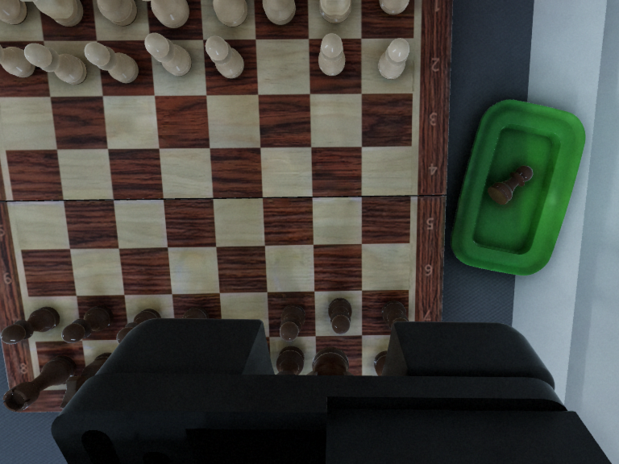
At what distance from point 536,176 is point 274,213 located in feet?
0.589

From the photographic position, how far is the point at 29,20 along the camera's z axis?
204 millimetres

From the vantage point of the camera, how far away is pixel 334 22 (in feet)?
0.626

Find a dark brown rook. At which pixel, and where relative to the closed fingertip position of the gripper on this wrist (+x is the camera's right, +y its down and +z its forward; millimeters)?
(62, 363), offset (-165, 16, 73)

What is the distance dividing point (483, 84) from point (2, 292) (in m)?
0.339

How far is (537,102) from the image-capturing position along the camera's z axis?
21.7cm

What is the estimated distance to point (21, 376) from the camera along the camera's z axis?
23.8 centimetres

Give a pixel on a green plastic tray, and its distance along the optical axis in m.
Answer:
[528,127], 0.210 m

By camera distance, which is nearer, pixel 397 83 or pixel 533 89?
pixel 397 83

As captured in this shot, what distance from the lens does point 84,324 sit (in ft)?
0.683

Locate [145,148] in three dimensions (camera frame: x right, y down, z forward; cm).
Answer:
(-9.7, -5.0, 21.0)

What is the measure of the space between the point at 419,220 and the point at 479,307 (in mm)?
91

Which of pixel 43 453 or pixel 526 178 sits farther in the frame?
pixel 43 453

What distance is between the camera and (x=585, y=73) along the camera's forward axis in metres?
0.212

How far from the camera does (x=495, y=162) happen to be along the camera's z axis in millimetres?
220

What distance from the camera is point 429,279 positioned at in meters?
0.210

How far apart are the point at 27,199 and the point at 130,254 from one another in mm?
68

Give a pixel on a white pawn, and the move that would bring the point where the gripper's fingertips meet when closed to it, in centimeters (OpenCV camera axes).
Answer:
[107, 60], offset (-11.2, -15.6, 2.7)

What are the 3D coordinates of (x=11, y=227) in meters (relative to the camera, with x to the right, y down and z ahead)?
(-0.182, -0.003, 0.223)

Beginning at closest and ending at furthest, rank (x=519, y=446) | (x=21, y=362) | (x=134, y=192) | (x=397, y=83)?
1. (x=519, y=446)
2. (x=397, y=83)
3. (x=134, y=192)
4. (x=21, y=362)
